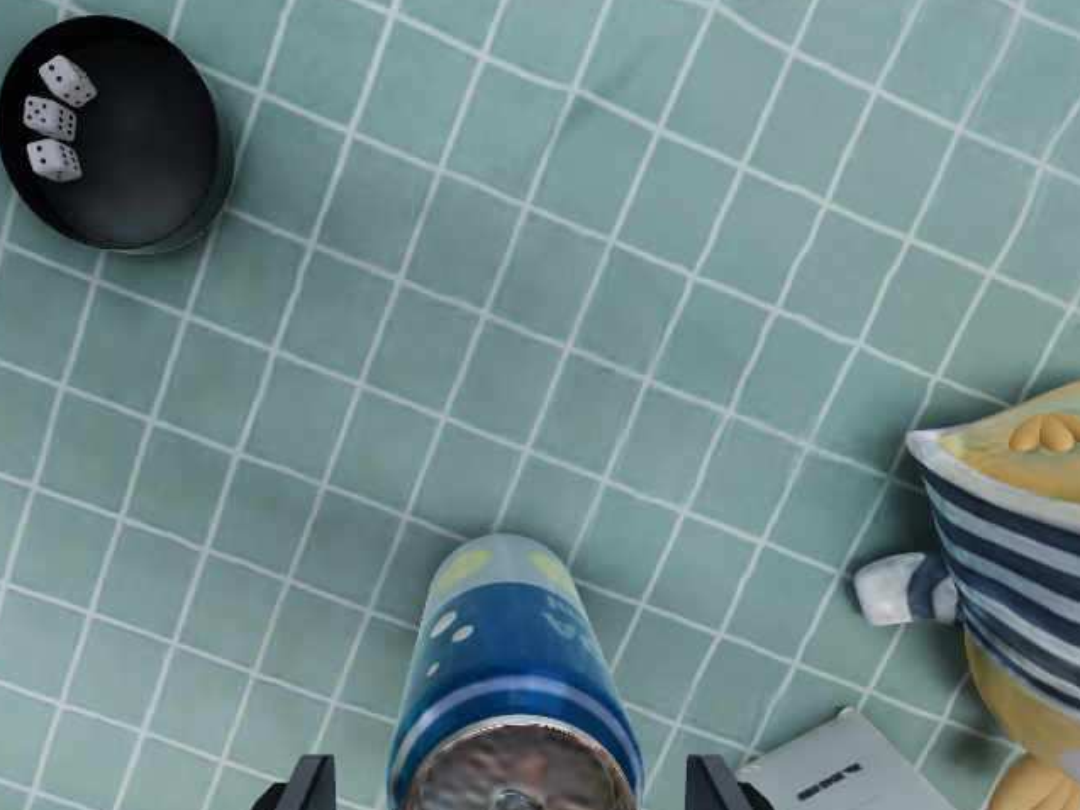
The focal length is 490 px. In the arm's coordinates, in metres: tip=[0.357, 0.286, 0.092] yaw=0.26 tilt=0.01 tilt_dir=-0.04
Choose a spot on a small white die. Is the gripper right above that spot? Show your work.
Small white die: pixel (61, 68)
Spot straight below the gripper: (501, 599)
Gap right in the image ~ -0.162 m
Gap up in the image ~ 0.210 m
Image right, in the arm's axes = (cos(yaw), sin(yaw)) = (cos(0.26), sin(0.26)) = (0.966, 0.257)
Image up, in the arm's axes = (-sin(yaw), cos(yaw)) = (-0.257, 0.966)
Move = gap right * image right + gap up * image up = -0.162 * (0.966, 0.257) + 0.210 * (-0.257, 0.966) = (-0.210, 0.161) m
Target = tip + move = (0.357, 0.286) + (-0.210, 0.161) = (0.147, 0.447) m
Length of the move = sqrt((-0.210)**2 + 0.161**2) = 0.265 m
Lined up (within 0.02 m)? 0.265 >= 0.02, so no
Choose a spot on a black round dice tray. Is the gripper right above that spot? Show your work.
Black round dice tray: pixel (141, 180)
Spot straight below the gripper: (501, 599)
Gap right in the image ~ -0.143 m
Gap up in the image ~ 0.175 m
Image right, in the arm's axes = (cos(yaw), sin(yaw)) = (cos(0.26), sin(0.26)) = (0.966, 0.257)
Image up, in the arm's axes = (-sin(yaw), cos(yaw)) = (-0.257, 0.966)
Move = gap right * image right + gap up * image up = -0.143 * (0.966, 0.257) + 0.175 * (-0.257, 0.966) = (-0.183, 0.132) m
Target = tip + move = (0.357, 0.286) + (-0.183, 0.132) = (0.174, 0.418) m
Length of the move = sqrt((-0.183)**2 + 0.132**2) = 0.226 m
Lined up (within 0.02 m)? 0.226 >= 0.02, so no
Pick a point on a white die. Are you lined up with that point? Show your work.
White die: pixel (56, 165)
Spot straight below the gripper: (501, 599)
Gap right in the image ~ -0.167 m
Gap up in the image ~ 0.176 m
Image right, in the arm's axes = (cos(yaw), sin(yaw)) = (cos(0.26), sin(0.26)) = (0.966, 0.257)
Image up, in the arm's axes = (-sin(yaw), cos(yaw)) = (-0.257, 0.966)
Move = gap right * image right + gap up * image up = -0.167 * (0.966, 0.257) + 0.176 * (-0.257, 0.966) = (-0.207, 0.127) m
Target = tip + move = (0.357, 0.286) + (-0.207, 0.127) = (0.150, 0.413) m
Length of the move = sqrt((-0.207)**2 + 0.127**2) = 0.243 m
Lined up (within 0.02 m)? 0.243 >= 0.02, so no
